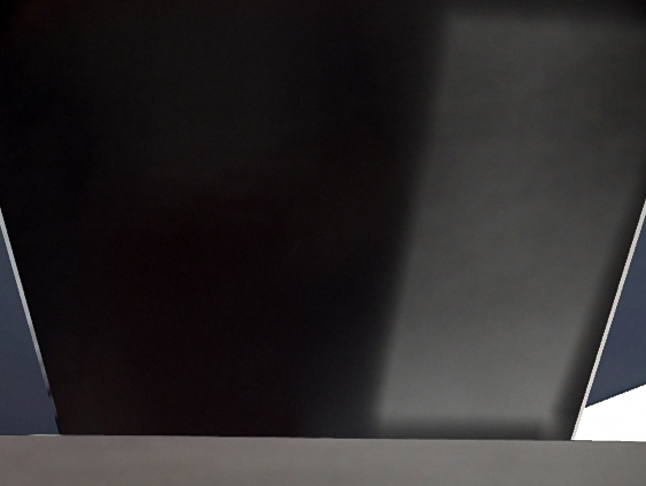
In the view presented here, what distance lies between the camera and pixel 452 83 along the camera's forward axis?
8.9 centimetres

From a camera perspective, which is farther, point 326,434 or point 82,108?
point 326,434

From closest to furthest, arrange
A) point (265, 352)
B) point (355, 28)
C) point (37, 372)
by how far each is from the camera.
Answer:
1. point (355, 28)
2. point (265, 352)
3. point (37, 372)

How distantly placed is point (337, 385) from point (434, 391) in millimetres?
14

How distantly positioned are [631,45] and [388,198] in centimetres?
3.0

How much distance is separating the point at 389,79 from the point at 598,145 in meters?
0.025

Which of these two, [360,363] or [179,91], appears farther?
[360,363]

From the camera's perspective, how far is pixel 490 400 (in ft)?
0.395

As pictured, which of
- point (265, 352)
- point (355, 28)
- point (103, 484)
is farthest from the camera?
point (265, 352)

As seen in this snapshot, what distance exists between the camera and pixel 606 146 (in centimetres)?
9.4

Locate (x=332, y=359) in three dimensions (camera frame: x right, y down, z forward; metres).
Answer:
(0.001, 0.016, 0.115)

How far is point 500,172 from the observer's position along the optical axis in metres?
0.096

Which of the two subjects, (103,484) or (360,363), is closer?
(103,484)

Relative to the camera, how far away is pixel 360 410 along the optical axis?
12.2cm

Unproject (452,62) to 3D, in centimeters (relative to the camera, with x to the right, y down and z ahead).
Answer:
(1.3, -1.9, 8.8)

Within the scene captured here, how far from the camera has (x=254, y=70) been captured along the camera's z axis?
0.088m

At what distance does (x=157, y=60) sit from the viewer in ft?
0.287

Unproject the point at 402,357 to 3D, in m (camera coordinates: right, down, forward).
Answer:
(0.011, 0.016, 0.115)

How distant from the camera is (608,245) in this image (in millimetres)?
103

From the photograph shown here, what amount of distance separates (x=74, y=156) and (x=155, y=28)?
0.019 metres

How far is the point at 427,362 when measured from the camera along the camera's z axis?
0.116 m

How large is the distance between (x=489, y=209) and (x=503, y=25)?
0.075ft

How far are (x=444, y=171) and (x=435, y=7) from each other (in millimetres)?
20
